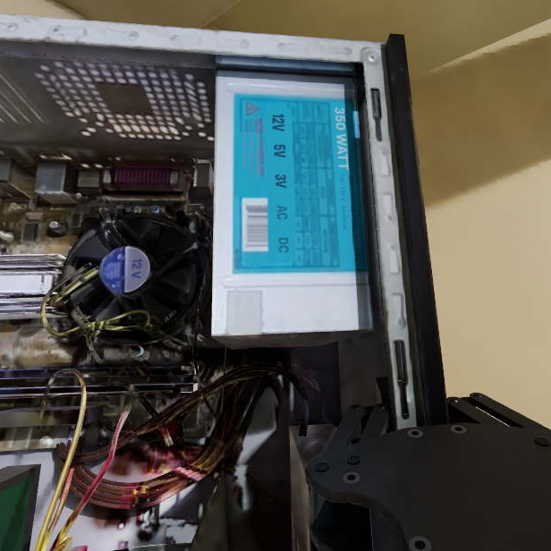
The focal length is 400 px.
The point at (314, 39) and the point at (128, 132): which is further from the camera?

point at (128, 132)

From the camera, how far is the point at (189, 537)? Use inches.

11.9

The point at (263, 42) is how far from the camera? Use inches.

7.5

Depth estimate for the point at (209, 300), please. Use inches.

12.8

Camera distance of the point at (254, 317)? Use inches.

6.9

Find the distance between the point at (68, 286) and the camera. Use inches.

10.8

